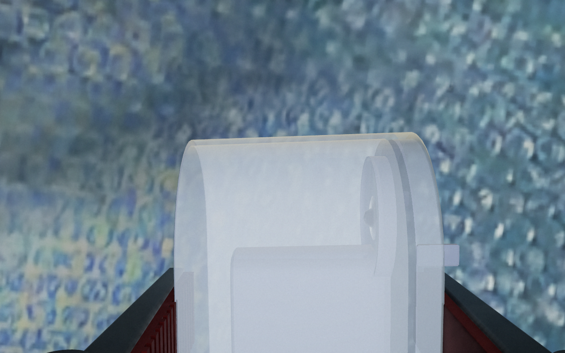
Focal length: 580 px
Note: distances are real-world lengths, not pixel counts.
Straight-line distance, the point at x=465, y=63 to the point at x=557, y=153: 49 mm.
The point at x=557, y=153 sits 219 mm from the camera.
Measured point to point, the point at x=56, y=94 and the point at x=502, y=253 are 178 mm apart.
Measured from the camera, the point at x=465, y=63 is 215 mm away.
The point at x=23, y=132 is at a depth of 213 mm.
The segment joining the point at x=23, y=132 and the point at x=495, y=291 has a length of 188 mm.
